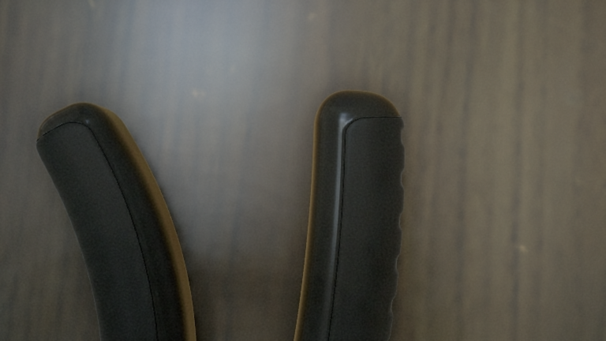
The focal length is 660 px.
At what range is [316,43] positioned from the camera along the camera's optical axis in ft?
0.544

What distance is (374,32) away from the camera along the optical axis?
0.545 ft

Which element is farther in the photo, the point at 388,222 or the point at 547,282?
the point at 547,282

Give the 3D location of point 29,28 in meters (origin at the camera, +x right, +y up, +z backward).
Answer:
(-0.068, 0.035, -0.165)

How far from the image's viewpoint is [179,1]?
165 mm

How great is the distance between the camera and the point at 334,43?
0.166 meters

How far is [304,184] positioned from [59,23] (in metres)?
0.073

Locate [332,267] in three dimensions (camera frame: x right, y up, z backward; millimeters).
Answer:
(6, -21, -144)

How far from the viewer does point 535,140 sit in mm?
167

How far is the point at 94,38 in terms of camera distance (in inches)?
6.49

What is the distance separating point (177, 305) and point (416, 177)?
0.217 ft

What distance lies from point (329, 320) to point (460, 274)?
0.041 meters

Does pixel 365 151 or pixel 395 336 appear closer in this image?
pixel 365 151

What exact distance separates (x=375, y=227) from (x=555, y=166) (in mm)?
54

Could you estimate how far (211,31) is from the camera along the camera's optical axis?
165 mm

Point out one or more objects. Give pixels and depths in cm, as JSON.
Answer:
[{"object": "black grip strengthener", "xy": [94, 185], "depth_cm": 14.2}]

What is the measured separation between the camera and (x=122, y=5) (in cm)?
16.5
